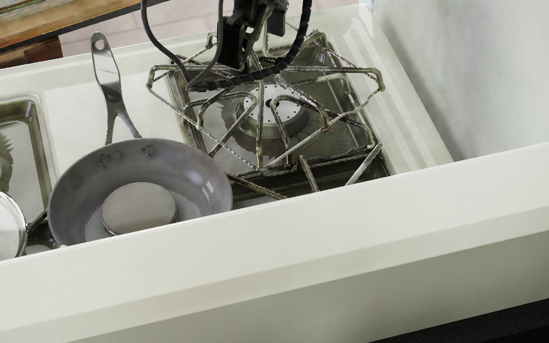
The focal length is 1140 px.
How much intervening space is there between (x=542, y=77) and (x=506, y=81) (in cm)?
9.2

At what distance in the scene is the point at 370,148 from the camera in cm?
138.8

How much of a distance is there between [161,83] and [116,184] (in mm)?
192

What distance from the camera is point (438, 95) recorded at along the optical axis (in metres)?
1.43

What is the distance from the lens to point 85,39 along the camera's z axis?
9.748ft

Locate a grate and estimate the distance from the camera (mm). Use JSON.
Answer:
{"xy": [290, 87], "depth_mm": 1369}

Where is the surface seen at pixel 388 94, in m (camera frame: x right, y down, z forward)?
(0.146, -0.098, 1.451)

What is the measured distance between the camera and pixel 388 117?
1.43 m

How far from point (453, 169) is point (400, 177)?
0.05 metres

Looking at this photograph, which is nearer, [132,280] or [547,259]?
[132,280]

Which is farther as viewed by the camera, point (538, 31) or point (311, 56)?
point (311, 56)

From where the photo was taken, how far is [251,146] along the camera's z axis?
1425mm

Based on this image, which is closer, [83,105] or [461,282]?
[461,282]

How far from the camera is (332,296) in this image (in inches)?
39.57

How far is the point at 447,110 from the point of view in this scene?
1410 millimetres

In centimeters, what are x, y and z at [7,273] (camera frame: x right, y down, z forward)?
(-21.4, 8.1, 91.0)

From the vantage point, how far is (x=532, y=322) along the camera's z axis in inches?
42.78

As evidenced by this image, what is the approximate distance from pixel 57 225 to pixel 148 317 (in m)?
0.40
